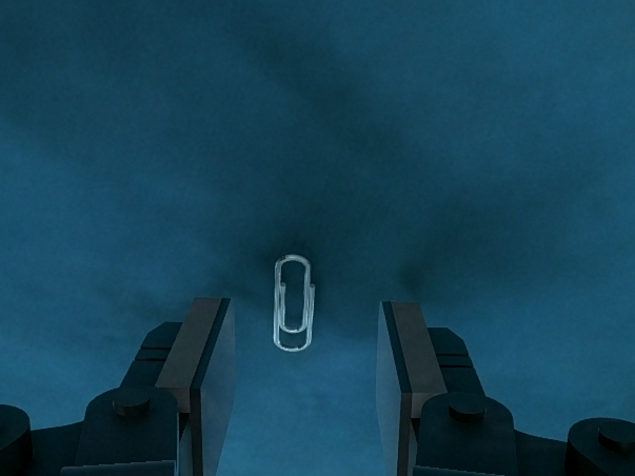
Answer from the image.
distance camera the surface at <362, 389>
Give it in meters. That's 0.182 meters.
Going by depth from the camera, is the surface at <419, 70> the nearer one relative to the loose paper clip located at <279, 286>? Yes
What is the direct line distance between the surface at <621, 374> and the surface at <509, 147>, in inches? I'd say 2.7 inches.
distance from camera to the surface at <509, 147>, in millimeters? It's 134 millimeters away.
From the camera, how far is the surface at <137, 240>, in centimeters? About 15.0 centimeters.
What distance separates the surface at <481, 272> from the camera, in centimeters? The camera is 15.5 centimeters from the surface at <481, 272>.
